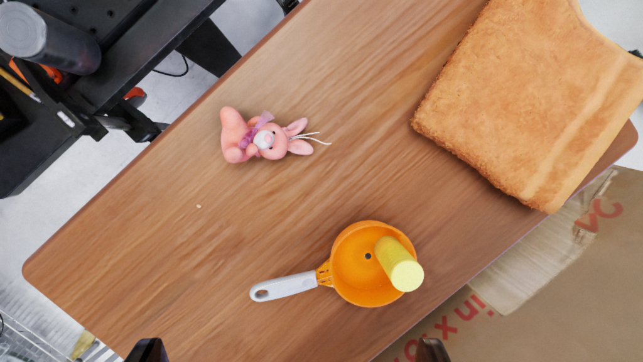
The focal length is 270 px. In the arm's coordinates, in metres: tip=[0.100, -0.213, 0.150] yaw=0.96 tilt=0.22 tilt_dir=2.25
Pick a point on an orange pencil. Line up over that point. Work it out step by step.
Orange pencil: pixel (20, 85)
Where the gripper would land: (301, 204)
Gap right in the image ≈ -0.298 m
Gap up in the image ≈ 0.126 m
Image right, in the arm's axes = (cos(yaw), sin(yaw)) = (cos(0.96), sin(0.96)) = (0.574, 0.819)
Image up, in the arm's axes = (-sin(yaw), cos(yaw)) = (-0.819, 0.574)
Move = gap right × image right + gap up × image up = -0.298 × (0.574, 0.819) + 0.126 × (-0.819, 0.574) = (-0.274, -0.172) m
New position = tip + move = (0.100, -0.213) + (-0.274, -0.172) = (-0.174, -0.385) m
Distance to move = √((-0.274)² + (-0.172)²) = 0.324 m
Lined up to begin with (within 0.02 m)? 0.324 ≥ 0.02, so no
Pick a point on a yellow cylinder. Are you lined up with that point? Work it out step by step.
Yellow cylinder: pixel (410, 280)
Where the gripper would land: (301, 204)
Gap right in the image ≈ 0.093 m
Gap up in the image ≈ -0.053 m
Image right, in the arm's axes = (cos(yaw), sin(yaw)) = (cos(0.96), sin(0.96)) = (0.574, 0.819)
Image up, in the arm's axes = (-sin(yaw), cos(yaw)) = (-0.819, 0.574)
Move = gap right × image right + gap up × image up = 0.093 × (0.574, 0.819) + (-0.053) × (-0.819, 0.574) = (0.097, 0.046) m
New position = tip + move = (0.100, -0.213) + (0.097, 0.046) = (0.197, -0.167) m
Distance to move = √(0.097² + 0.046²) = 0.107 m
Lined up (within 0.02 m)? 0.107 ≥ 0.02, so no
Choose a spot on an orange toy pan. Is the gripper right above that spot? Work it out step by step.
Orange toy pan: pixel (339, 272)
Where the gripper would land: (301, 204)
Gap right in the image ≈ 0.040 m
Gap up in the image ≈ -0.076 m
Image right, in the arm's axes = (cos(yaw), sin(yaw)) = (cos(0.96), sin(0.96)) = (0.574, 0.819)
Image up, in the arm's axes = (-sin(yaw), cos(yaw)) = (-0.819, 0.574)
Move = gap right × image right + gap up × image up = 0.040 × (0.574, 0.819) + (-0.076) × (-0.819, 0.574) = (0.085, -0.011) m
New position = tip + move = (0.100, -0.213) + (0.085, -0.011) = (0.185, -0.224) m
Distance to move = √(0.085² + (-0.011)²) = 0.086 m
Lined up (within 0.02 m)? 0.086 ≥ 0.02, so no
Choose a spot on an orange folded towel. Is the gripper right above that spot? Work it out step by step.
Orange folded towel: pixel (547, 60)
Where the gripper would land: (301, 204)
Gap right in the image ≈ 0.237 m
Gap up in the image ≈ 0.141 m
Image right, in the arm's axes = (cos(yaw), sin(yaw)) = (cos(0.96), sin(0.96)) = (0.574, 0.819)
Image up, in the arm's axes = (-sin(yaw), cos(yaw)) = (-0.819, 0.574)
Move = gap right × image right + gap up × image up = 0.237 × (0.574, 0.819) + 0.141 × (-0.819, 0.574) = (0.021, 0.275) m
New position = tip + move = (0.100, -0.213) + (0.021, 0.275) = (0.121, 0.062) m
Distance to move = √(0.021² + 0.275²) = 0.276 m
Lined up (within 0.02 m)? 0.276 ≥ 0.02, so no
